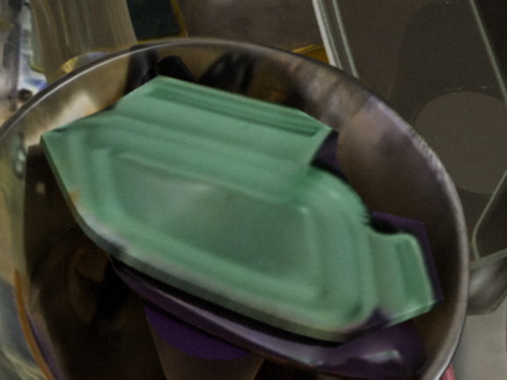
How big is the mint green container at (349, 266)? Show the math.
True span ≈ 19.6 cm
Edge pixels: (58, 126), (439, 279)
Span in pixels = sqrt((439 - 58)^2 + (279 - 126)^2) = 411 px
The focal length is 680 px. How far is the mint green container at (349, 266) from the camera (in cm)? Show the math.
Distance = focal length * true span / span in pixels = 680 * 19.6 / 411 = 32.4 cm
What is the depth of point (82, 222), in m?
0.299
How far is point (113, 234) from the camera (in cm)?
29.6
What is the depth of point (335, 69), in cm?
37.5
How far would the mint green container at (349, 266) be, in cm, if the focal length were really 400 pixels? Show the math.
Distance = focal length * true span / span in pixels = 400 * 19.6 / 411 = 19.1 cm
